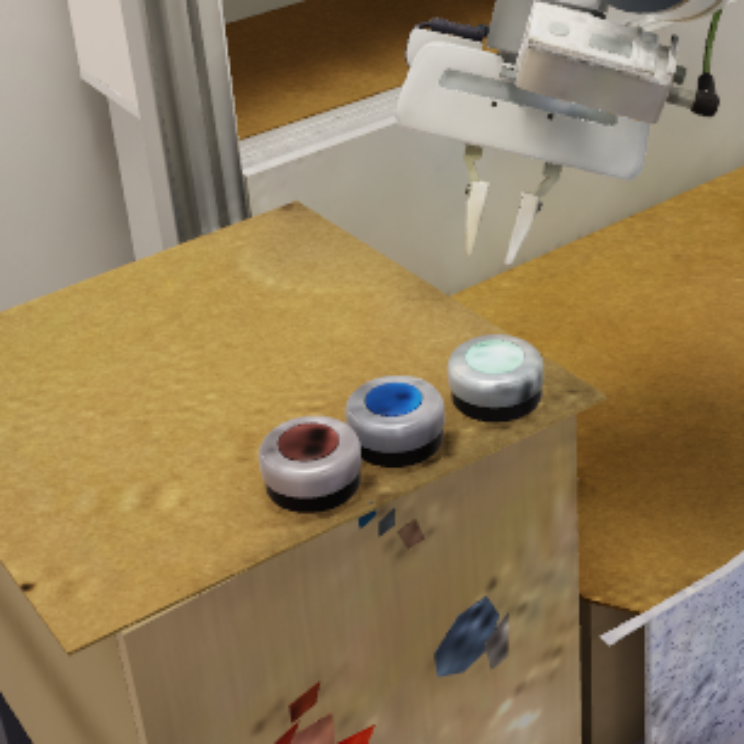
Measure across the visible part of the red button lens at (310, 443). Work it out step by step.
Physical size ≈ 4.2 cm
Endpoints: (279, 443), (338, 443)
Size in pixels = 338 − 279 = 59 px
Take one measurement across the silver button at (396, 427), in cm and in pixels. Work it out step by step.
Physical size ≈ 7.2 cm
Endpoints: (396, 375), (396, 467)
Size in pixels = 467 − 375 = 92 px
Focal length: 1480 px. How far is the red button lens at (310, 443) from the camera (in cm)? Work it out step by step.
Depth = focal length × physical size / size in pixels = 1480 × 4.2 / 59 = 105.4 cm
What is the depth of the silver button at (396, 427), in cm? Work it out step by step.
Depth = focal length × physical size / size in pixels = 1480 × 7.2 / 92 = 115.8 cm
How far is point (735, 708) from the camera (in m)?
1.34
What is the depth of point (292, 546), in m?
1.01
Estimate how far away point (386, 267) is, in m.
1.32
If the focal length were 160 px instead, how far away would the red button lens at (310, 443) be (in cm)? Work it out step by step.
Depth = focal length × physical size / size in pixels = 160 × 4.2 / 59 = 11.4 cm
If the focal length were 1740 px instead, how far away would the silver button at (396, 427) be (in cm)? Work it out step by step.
Depth = focal length × physical size / size in pixels = 1740 × 7.2 / 92 = 136.2 cm
